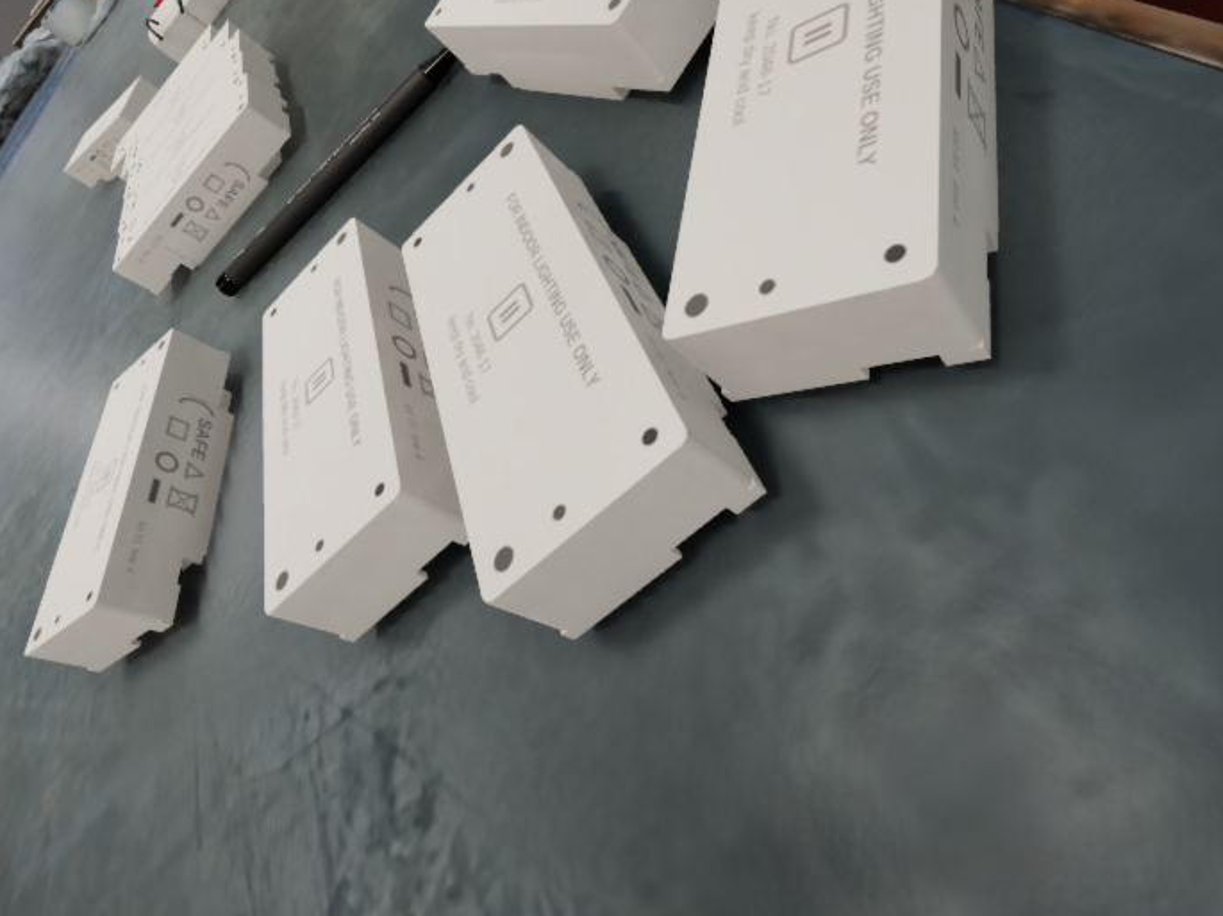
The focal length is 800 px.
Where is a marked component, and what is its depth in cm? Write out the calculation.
Pixel: (227, 31)
Edge pixels: (121, 172), (231, 23)
Size in the image = sqrt((231 - 121)**2 + (172 - 23)**2) = 185 px
Real size ~ 9.9 cm
Distance = focal length * real size / size in the image = 800 * 9.9 / 185 = 42.8 cm
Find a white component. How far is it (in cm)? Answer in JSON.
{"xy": [93, 579], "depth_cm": 20.2}
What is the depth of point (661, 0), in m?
0.160
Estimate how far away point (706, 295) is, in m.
0.107
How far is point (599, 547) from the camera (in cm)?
10.8
